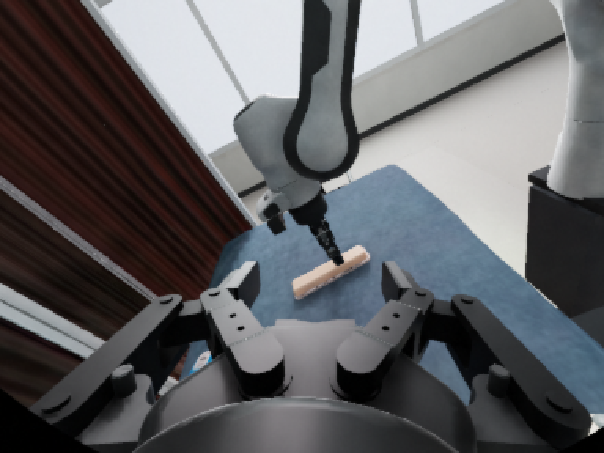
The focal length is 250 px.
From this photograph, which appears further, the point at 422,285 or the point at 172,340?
the point at 422,285

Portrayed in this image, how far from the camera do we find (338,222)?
2.430 feet

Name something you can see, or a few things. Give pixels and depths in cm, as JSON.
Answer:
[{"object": "beige long case", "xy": [327, 276], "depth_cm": 56.8}]

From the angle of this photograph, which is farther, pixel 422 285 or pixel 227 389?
pixel 422 285

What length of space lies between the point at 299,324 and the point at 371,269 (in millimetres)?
475

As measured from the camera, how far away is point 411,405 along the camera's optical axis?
0.195 ft

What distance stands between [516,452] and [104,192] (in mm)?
1042

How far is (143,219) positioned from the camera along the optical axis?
35.85 inches

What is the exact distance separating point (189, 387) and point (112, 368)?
2.6cm

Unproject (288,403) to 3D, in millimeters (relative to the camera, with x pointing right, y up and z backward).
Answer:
(-1, -25, -36)

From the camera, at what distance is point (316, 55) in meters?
0.266

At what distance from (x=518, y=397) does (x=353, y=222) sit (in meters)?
0.656

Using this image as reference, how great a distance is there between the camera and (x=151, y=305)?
0.112 m

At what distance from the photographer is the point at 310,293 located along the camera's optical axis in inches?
22.72

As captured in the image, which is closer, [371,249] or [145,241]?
[371,249]

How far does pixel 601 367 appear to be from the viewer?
0.252 metres

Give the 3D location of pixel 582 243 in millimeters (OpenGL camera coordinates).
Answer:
(552, -32, -420)

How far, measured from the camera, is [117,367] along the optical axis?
0.261ft
